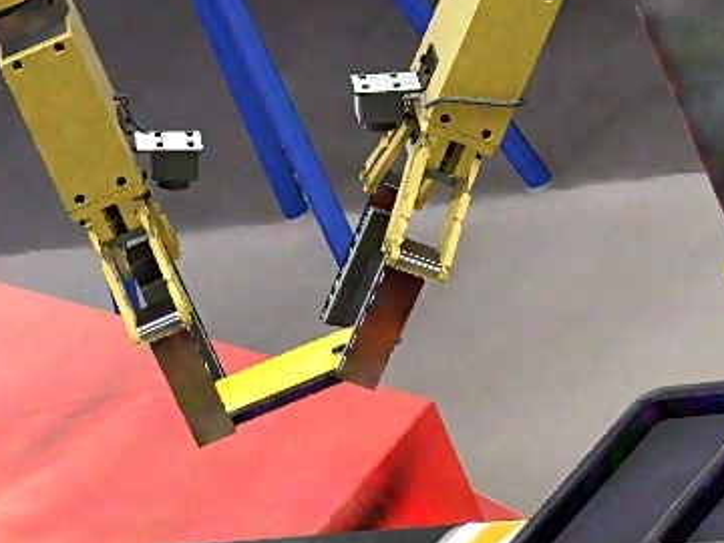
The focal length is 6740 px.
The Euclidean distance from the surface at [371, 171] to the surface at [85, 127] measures 0.19 m.
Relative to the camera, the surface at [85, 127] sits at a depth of 3.40 m.
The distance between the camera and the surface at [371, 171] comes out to 3.52 m.
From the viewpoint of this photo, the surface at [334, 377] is 3.48 m away.
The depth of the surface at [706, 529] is 3.31 m.
